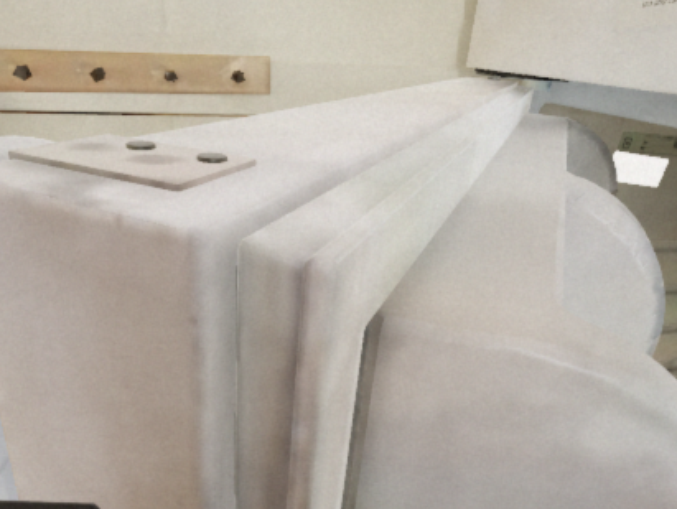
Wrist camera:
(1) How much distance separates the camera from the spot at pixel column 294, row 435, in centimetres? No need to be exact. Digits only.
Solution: 11
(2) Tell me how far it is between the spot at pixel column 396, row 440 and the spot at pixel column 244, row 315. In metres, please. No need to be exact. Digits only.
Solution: 0.07
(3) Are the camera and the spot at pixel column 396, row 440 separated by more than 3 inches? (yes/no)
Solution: Yes.
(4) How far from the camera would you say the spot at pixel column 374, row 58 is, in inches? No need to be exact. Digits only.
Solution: 28
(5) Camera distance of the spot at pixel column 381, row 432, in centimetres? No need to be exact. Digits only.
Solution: 15
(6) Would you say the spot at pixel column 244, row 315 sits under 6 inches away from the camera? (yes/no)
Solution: Yes.
